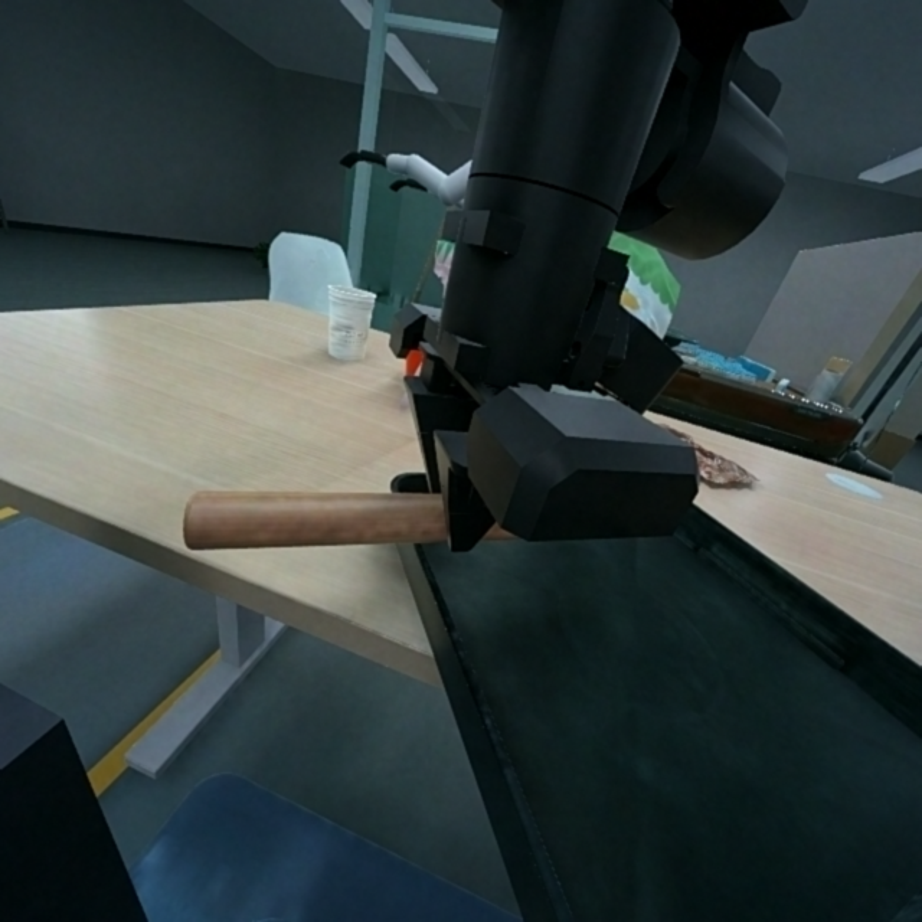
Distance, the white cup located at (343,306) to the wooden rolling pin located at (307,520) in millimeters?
503 millimeters
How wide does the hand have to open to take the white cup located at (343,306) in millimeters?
60 millimeters
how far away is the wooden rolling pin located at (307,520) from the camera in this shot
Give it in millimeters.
171 millimeters
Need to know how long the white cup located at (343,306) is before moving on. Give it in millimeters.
118 millimeters
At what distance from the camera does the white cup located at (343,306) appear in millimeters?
589 millimeters
